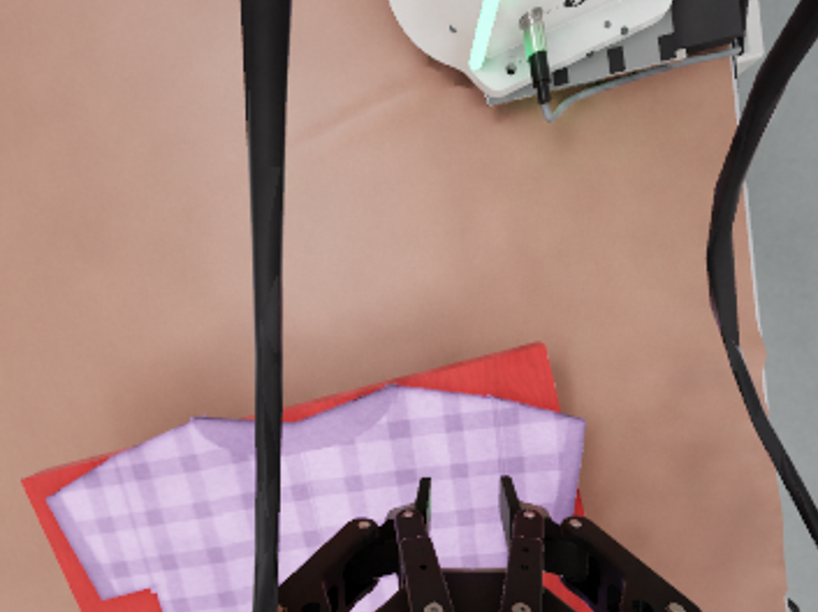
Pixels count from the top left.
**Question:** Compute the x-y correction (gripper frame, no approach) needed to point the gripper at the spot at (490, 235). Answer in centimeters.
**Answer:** 2.7 to the right, then 16.2 up

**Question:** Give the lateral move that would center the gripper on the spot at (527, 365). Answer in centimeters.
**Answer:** 4.9 to the right

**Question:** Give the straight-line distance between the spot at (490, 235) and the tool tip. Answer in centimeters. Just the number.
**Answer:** 22.5

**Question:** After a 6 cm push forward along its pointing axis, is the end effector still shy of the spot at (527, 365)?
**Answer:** yes

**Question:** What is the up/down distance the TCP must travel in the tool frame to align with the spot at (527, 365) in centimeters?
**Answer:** 5.7 up

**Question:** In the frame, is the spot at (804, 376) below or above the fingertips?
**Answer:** above

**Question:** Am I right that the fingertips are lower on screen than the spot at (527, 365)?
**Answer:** yes

